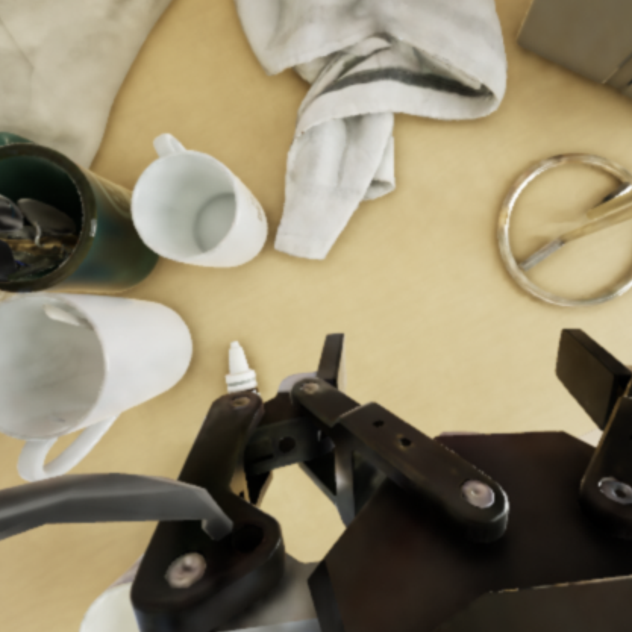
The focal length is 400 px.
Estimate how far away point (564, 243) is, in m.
0.34
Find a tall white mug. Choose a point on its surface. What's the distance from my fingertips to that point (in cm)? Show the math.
Where the fingertips would meet: pixel (448, 339), depth ≈ 17.3 cm
Tall white mug: pixel (55, 366), depth ≈ 29.9 cm
Forward = object depth - fingertip depth = 29.9 - 17.3 = 12.6 cm
Right of the fingertips ≈ -27.1 cm
Down from the fingertips ≈ 3.2 cm
Straight-line distance = √(forward² + right² + down²) = √(12.6² + (-27.1)² + 3.2²) = 30.1 cm
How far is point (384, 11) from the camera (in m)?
0.31
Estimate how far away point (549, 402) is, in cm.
34.8
